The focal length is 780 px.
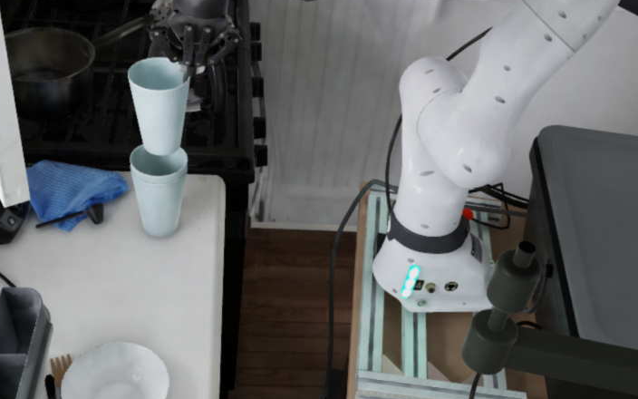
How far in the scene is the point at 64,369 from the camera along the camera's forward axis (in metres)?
1.075

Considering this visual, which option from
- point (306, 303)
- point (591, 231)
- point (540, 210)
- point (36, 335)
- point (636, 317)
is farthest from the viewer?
point (306, 303)

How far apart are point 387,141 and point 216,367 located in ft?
4.828

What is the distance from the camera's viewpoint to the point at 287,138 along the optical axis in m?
2.446

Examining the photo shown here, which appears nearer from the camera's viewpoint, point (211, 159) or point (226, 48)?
point (226, 48)

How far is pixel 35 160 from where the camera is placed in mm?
1401

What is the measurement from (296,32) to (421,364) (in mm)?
1213

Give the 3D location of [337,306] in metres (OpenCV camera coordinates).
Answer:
(0.059, 0.339, 2.467)

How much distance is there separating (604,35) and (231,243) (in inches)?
53.26

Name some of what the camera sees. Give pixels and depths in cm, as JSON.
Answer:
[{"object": "stove grates", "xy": [244, 29], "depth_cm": 176.5}, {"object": "pale teal cup", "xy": [155, 108], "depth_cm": 110.6}, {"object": "cutlery caddy", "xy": [22, 337], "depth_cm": 102.8}, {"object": "metal pot", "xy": [49, 90], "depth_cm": 137.3}]

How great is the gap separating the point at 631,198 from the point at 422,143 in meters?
0.420

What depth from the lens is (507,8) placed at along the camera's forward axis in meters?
2.191

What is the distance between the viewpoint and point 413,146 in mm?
1217

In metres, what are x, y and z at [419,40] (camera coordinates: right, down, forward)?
(0.290, -0.460, 2.241)

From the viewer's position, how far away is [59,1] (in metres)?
1.718

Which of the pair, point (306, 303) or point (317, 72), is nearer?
point (317, 72)

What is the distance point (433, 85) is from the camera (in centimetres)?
115.7

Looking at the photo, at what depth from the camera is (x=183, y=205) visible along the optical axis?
1.354 meters
